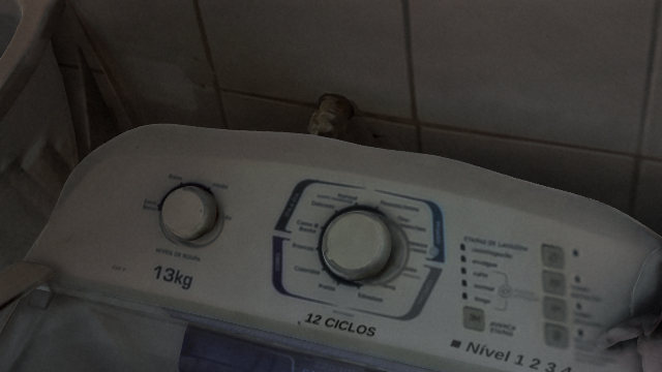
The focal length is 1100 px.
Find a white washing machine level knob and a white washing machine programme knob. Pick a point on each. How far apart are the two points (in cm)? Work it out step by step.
White washing machine level knob: at (189, 220), depth ~ 96.1 cm
White washing machine programme knob: at (352, 249), depth ~ 91.5 cm
Difference across the image ~ 14.2 cm
Depth difference = 96.1 - 91.5 = 4.6 cm
Total distance = sqrt(difference across the image**2 + depth difference**2) = sqrt(14.2**2 + 4.6**2) = 14.9 cm
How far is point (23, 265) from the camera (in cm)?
98.8
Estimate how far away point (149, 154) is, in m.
1.004
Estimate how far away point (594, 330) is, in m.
0.866
